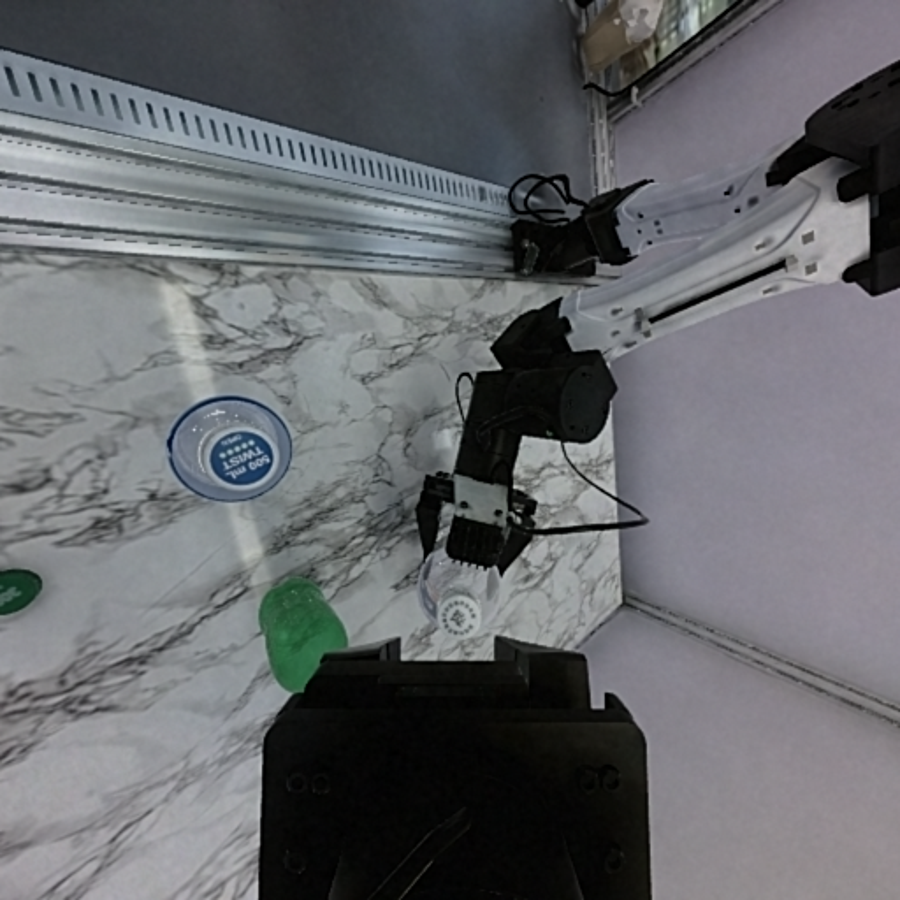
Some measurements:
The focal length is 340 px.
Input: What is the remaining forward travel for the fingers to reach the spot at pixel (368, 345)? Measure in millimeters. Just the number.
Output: 194
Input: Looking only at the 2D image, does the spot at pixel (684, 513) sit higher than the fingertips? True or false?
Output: True.
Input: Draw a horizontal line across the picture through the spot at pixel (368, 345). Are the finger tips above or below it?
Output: Below.
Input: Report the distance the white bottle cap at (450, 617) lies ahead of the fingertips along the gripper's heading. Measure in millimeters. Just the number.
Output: 35
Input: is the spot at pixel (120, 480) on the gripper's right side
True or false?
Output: False.
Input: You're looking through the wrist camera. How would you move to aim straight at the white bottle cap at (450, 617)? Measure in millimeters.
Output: left 1; up 3
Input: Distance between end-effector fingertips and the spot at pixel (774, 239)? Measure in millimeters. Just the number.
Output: 321
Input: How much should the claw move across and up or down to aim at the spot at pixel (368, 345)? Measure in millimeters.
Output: left 97; up 246
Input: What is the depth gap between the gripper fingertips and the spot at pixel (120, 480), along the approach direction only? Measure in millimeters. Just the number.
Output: 89
